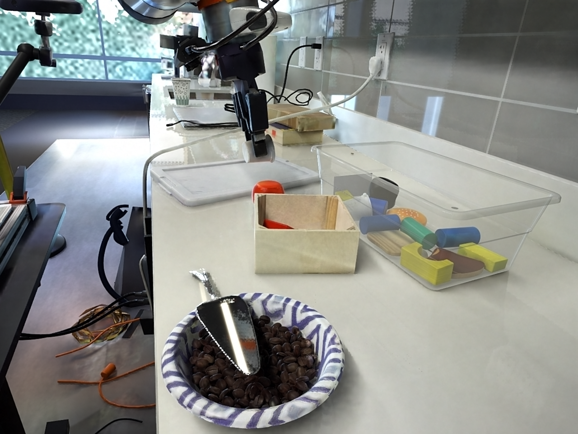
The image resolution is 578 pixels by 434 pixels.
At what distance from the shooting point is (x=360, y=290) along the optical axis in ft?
1.536

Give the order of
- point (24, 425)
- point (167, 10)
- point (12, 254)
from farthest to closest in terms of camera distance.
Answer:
point (24, 425) → point (12, 254) → point (167, 10)

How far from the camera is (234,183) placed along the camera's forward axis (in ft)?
2.580

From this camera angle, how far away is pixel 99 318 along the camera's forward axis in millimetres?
1010

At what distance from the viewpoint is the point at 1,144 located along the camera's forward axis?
1.925 meters

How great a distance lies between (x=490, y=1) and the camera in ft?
2.257

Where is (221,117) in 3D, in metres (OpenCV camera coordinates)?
(-0.268, -0.392, 1.491)

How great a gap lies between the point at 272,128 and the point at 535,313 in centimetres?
92.2

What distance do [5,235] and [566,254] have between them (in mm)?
917

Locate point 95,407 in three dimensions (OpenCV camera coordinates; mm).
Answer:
(-647, 638, 1269)

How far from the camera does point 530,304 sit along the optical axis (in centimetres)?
46.2

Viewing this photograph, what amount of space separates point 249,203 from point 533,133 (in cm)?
50.1

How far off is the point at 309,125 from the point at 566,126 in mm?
699

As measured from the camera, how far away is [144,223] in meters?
0.978

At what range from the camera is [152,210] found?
0.659 metres

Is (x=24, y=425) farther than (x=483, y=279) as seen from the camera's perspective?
Yes
